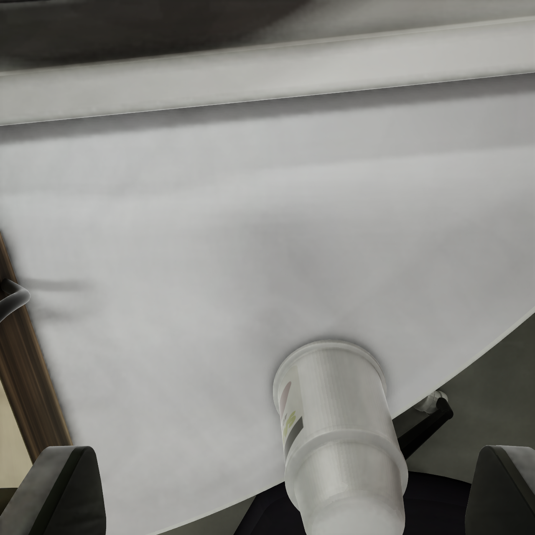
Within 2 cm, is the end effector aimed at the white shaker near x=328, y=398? No
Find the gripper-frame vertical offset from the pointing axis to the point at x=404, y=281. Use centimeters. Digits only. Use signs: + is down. +1.0
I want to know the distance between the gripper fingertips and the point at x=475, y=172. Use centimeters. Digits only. 13.2
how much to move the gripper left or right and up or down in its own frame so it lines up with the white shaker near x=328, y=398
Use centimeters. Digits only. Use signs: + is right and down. [+1.8, +3.7]
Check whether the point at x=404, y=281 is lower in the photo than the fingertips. No
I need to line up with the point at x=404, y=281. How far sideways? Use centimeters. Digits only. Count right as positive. +5.0
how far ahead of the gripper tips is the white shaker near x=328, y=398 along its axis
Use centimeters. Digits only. 6.7
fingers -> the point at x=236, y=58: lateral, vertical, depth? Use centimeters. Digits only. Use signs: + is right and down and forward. [-1.1, -6.7, +8.1]
